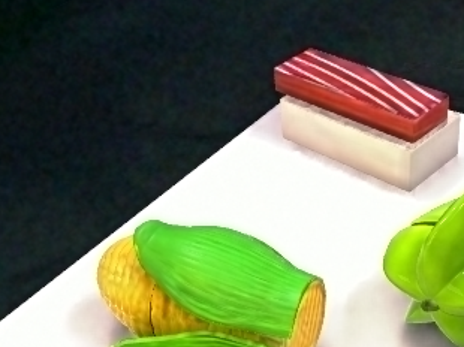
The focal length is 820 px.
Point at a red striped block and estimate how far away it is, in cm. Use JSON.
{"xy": [355, 84], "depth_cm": 34.8}
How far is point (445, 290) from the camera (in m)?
0.247
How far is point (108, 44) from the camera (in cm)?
48.9
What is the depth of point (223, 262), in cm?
24.2
